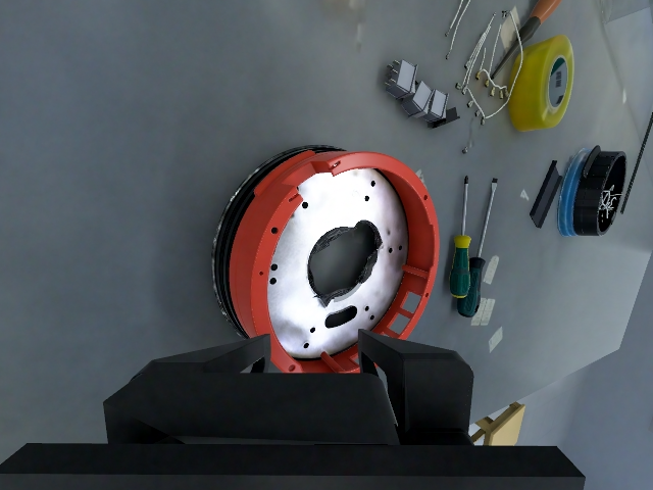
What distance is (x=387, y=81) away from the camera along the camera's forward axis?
0.301 m

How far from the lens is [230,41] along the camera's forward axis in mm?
209

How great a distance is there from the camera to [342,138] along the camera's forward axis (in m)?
0.283

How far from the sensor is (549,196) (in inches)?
24.54

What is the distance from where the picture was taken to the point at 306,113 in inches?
10.08

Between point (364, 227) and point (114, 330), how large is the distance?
0.261 meters

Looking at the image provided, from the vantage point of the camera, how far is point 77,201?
0.179 m

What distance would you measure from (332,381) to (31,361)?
23.9 centimetres

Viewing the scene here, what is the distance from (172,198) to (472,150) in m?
0.431

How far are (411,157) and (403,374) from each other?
0.326m

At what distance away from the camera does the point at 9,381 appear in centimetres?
17.8

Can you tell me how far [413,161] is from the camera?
0.351 m

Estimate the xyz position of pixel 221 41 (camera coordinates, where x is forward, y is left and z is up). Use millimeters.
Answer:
(206, 82, 160)

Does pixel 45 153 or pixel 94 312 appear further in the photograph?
pixel 94 312

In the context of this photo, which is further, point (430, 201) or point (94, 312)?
point (430, 201)

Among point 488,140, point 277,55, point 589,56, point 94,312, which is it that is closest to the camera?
point 94,312

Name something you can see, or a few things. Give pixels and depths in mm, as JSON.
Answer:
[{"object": "round base plate", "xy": [401, 193], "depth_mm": 298}, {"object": "long green handled screwdriver", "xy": [473, 298], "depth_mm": 457}, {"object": "grey rocker switch", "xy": [394, 86], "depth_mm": 288}, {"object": "yellow tape roll", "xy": [531, 101], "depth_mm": 423}, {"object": "black round tub", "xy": [593, 180], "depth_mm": 620}, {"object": "small yellow green screwdriver", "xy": [457, 286], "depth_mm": 433}]

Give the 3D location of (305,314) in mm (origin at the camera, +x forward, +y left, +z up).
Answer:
(263, 21, -70)
